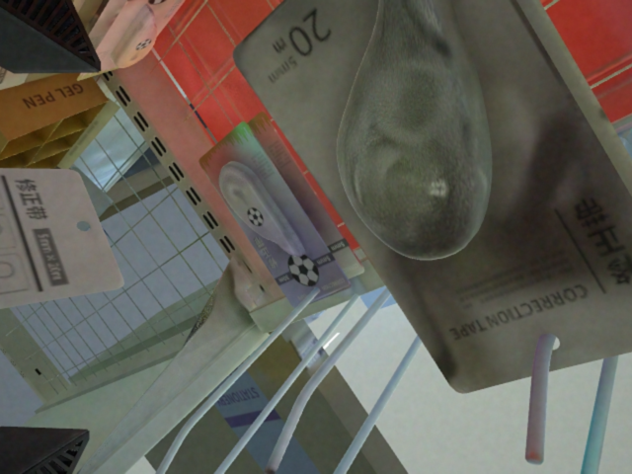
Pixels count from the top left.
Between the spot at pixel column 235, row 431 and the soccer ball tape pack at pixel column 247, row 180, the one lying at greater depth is the spot at pixel column 235, row 431.
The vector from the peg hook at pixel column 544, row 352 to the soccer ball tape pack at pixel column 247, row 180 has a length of 31.9 centimetres.
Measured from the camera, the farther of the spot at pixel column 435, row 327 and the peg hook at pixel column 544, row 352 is the spot at pixel column 435, row 327.
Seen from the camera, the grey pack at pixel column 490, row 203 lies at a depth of 18.5 centimetres.
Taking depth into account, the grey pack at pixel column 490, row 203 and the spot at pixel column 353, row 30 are 7.3 centimetres apart.
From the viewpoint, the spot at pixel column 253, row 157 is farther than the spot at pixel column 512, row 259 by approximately 27.3 centimetres.
